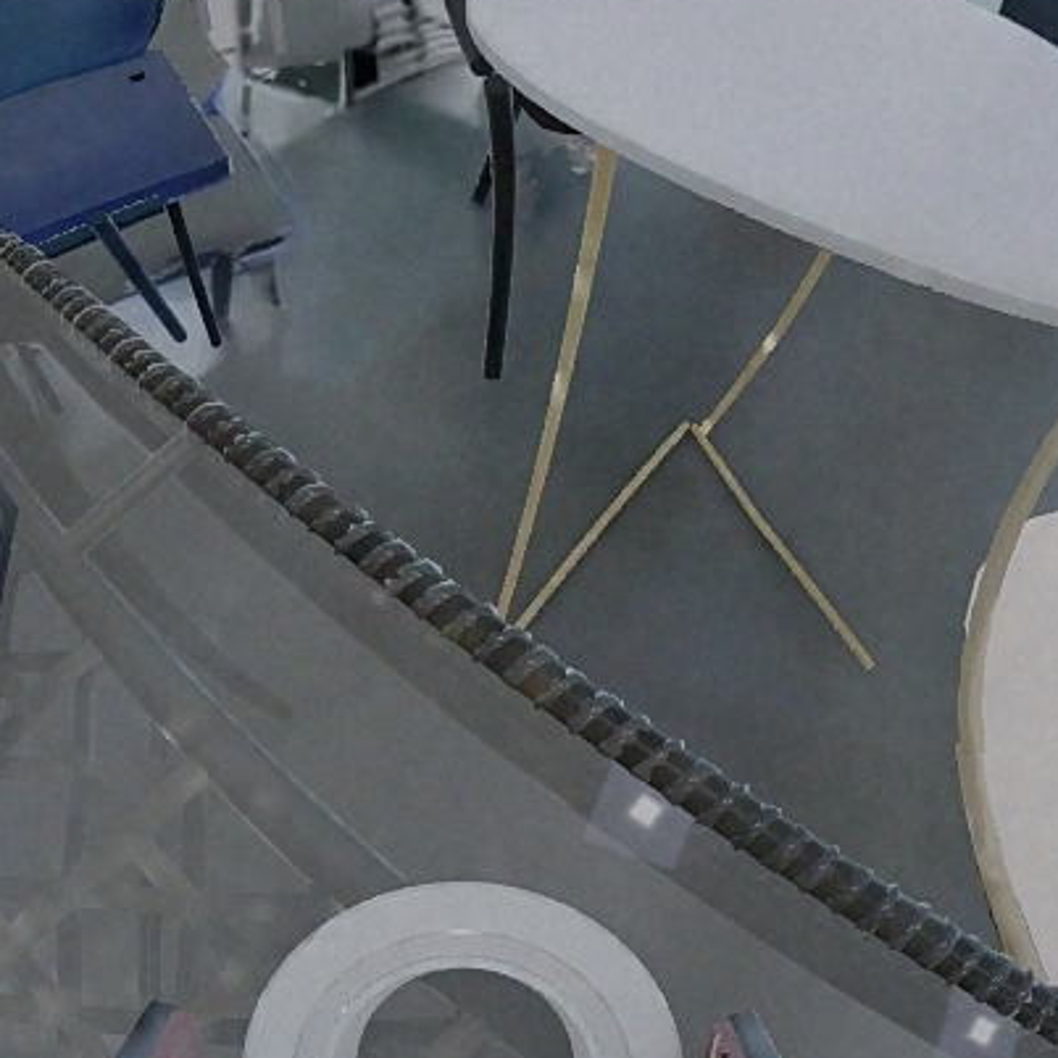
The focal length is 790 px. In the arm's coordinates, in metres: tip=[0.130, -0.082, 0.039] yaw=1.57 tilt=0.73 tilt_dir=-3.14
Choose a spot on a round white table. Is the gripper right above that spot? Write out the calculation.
Round white table: pixel (680, 30)
Spot straight below the gripper: (454, 1014)
Error right in the image ≈ 0.107 m
Error up in the image ≈ 0.407 m
Image right, in the arm's axes = (cos(yaw), sin(yaw)) = (cos(1.57), sin(1.57)) = (0.001, 1.000)
Image up, in the arm's axes = (-sin(yaw), cos(yaw)) = (-1.000, 0.001)
Move = error right × image right + error up × image up = 0.107 × (0.001, 1.000) + 0.407 × (-1.000, 0.001) = (-0.407, 0.107) m
Target = tip + move = (0.130, -0.082) + (-0.407, 0.107) = (-0.277, 0.025) m
Distance to move = √((-0.407)² + 0.107²) = 0.421 m
Lined up (within 0.02 m)? 0.421 ≥ 0.02, so no
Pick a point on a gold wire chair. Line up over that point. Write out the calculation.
Gold wire chair: pixel (969, 780)
Spot straight below the gripper: (454, 1014)
Error right in the image ≈ 0.257 m
Error up in the image ≈ 0.076 m
Image right, in the arm's axes = (cos(yaw), sin(yaw)) = (cos(1.57), sin(1.57)) = (0.001, 1.000)
Image up, in the arm's axes = (-sin(yaw), cos(yaw)) = (-1.000, 0.001)
Move = error right × image right + error up × image up = 0.257 × (0.001, 1.000) + 0.076 × (-1.000, 0.001) = (-0.076, 0.257) m
Target = tip + move = (0.130, -0.082) + (-0.076, 0.257) = (0.054, 0.175) m
Distance to move = √((-0.076)² + 0.257²) = 0.268 m
Lined up to begin with (within 0.02 m)? 0.268 ≥ 0.02, so no
